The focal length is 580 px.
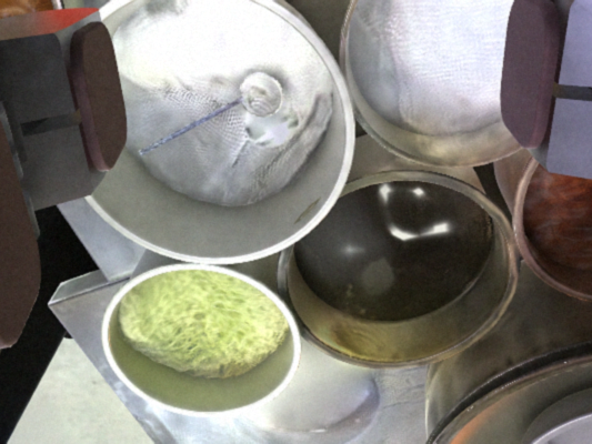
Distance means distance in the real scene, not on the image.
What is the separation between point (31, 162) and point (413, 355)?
417mm

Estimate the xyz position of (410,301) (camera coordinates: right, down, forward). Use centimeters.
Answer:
(10.0, 7.0, 50.8)

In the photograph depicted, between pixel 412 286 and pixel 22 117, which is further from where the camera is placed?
pixel 412 286

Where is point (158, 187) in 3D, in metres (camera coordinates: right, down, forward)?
(-0.111, -0.028, 0.462)

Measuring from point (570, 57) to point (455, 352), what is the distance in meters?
0.396

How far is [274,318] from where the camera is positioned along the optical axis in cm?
48.6

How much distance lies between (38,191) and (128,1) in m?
0.253

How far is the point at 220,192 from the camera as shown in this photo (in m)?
0.468

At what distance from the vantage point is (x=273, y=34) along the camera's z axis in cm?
40.9

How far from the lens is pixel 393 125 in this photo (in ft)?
1.379

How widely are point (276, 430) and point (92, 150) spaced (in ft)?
1.977

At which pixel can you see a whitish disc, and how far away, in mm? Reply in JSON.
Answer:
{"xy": [269, 96], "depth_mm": 430}

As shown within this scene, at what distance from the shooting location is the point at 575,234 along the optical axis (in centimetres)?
44.9

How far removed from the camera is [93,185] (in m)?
0.120

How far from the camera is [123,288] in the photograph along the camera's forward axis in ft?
1.415

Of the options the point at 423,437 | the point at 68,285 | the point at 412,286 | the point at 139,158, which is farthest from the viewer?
the point at 423,437

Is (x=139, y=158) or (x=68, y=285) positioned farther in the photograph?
(x=68, y=285)

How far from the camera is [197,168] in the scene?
46.2 centimetres
